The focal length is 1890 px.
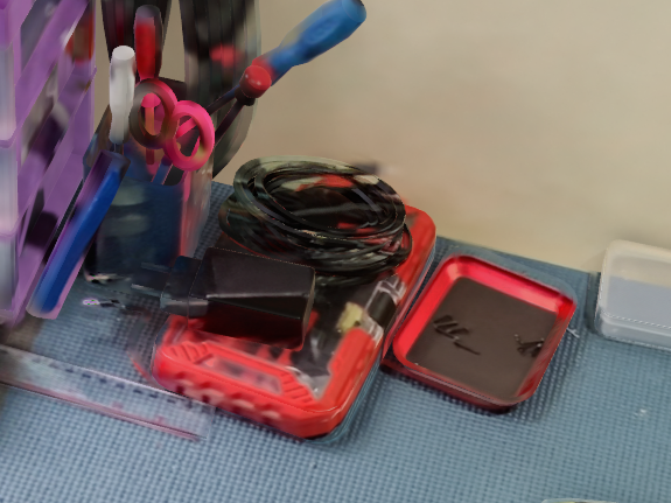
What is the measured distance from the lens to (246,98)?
1011 millimetres

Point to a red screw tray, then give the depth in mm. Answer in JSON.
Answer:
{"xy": [512, 335], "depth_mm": 1094}

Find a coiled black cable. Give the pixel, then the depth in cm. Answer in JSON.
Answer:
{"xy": [358, 208], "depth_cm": 110.3}

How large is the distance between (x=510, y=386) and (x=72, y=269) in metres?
0.254

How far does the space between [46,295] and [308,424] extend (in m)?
0.158

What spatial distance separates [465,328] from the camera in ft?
3.588

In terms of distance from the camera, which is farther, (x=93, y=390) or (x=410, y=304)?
(x=410, y=304)

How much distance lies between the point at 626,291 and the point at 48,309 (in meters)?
0.337

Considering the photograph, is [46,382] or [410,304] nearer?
[46,382]

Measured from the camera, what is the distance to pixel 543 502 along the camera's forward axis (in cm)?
98.4

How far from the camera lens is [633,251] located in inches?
44.53

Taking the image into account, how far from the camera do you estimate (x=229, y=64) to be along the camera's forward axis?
106.7 centimetres

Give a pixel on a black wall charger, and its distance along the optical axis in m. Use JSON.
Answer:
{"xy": [247, 308], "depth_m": 1.019}

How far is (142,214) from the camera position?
1042 millimetres

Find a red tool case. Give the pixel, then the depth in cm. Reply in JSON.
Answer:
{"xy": [182, 363], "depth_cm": 102.3}

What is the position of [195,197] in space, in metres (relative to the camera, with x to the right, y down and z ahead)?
(-0.080, -0.031, 1.078)

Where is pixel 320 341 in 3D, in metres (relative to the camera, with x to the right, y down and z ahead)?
(-0.008, 0.050, 1.046)

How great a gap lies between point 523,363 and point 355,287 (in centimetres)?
10.5

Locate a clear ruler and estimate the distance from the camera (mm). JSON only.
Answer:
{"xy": [95, 392], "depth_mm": 1030}

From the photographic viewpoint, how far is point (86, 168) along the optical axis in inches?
40.49

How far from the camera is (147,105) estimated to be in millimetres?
1051
